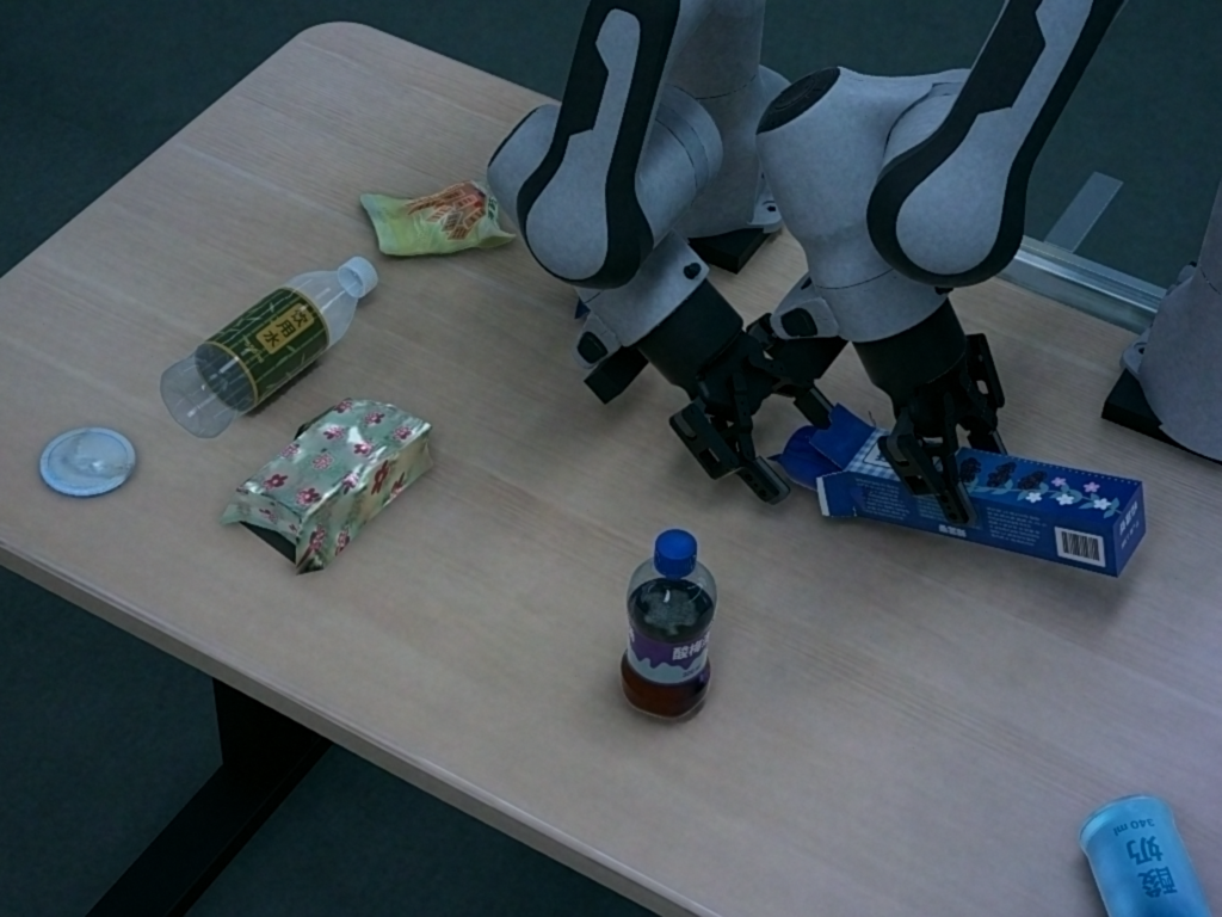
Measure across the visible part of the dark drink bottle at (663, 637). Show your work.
Physical size: about 5.4 cm
Opposite edges: (629, 635), (707, 641)
Apparent size = sqrt((707 - 629)^2 + (641 - 635)^2) = 78 px
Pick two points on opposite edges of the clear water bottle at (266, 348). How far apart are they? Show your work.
Physical size: about 6.4 cm
Opposite edges: (241, 314), (289, 379)
Apparent size = sqrt((289 - 241)^2 + (379 - 314)^2) = 81 px
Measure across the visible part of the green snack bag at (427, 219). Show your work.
Physical size: about 10.6 cm
Opposite edges: (374, 227), (497, 211)
Apparent size = sqrt((497 - 374)^2 + (227 - 211)^2) = 124 px
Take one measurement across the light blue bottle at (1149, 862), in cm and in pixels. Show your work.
Physical size: about 6.1 cm
Opposite edges: (1096, 884), (1184, 849)
Apparent size = sqrt((1184 - 1096)^2 + (884 - 849)^2) = 95 px
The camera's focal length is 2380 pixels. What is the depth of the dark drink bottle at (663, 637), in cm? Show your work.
Distance = focal length * physical size / apparent size = 2380 * 5.4 / 78 = 164.8 cm
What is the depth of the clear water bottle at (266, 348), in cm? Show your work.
Distance = focal length * physical size / apparent size = 2380 * 6.4 / 81 = 188.0 cm
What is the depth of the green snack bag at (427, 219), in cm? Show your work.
Distance = focal length * physical size / apparent size = 2380 * 10.6 / 124 = 203.5 cm
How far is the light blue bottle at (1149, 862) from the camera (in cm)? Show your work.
Distance = focal length * physical size / apparent size = 2380 * 6.1 / 95 = 152.8 cm
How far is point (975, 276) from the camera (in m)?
1.53
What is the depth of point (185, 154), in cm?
210.9
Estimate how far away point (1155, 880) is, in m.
1.52
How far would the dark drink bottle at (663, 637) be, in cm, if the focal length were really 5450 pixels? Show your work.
Distance = focal length * physical size / apparent size = 5450 * 5.4 / 78 = 377.3 cm
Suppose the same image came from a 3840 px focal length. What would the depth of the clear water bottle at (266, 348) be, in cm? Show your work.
Distance = focal length * physical size / apparent size = 3840 * 6.4 / 81 = 303.4 cm
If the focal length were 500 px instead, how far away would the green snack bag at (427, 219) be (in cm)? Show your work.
Distance = focal length * physical size / apparent size = 500 * 10.6 / 124 = 42.7 cm
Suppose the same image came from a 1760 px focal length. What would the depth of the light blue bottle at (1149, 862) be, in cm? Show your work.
Distance = focal length * physical size / apparent size = 1760 * 6.1 / 95 = 113.0 cm
